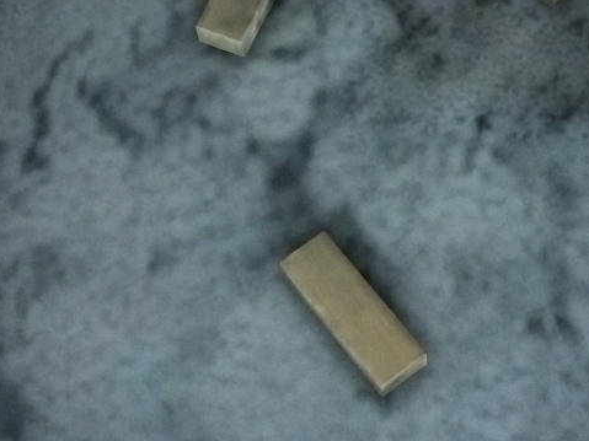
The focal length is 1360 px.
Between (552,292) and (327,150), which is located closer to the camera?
(552,292)

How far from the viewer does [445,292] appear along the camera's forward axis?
61.7 cm

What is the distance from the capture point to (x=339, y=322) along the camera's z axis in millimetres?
599

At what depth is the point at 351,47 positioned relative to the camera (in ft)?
2.212

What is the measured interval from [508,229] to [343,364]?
0.326 ft

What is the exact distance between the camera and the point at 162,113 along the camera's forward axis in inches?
26.33

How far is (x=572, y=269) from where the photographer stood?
24.24 inches

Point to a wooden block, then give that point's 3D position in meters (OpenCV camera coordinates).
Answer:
[325,288], at (0.014, 0.030, 0.607)

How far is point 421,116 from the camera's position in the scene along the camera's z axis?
2.149 ft

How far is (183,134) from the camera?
663 mm

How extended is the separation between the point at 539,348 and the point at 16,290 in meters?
0.241

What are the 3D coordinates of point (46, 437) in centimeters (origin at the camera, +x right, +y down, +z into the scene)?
(-11.0, 9.6, 60.7)

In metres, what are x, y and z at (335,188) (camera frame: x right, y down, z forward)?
(0.019, -0.015, 0.643)

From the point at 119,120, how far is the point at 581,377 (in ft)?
0.829

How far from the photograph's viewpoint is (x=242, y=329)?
2.030 ft

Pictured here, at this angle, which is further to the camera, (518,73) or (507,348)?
(518,73)

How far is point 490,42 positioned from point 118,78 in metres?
0.184

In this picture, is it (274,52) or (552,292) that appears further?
(274,52)
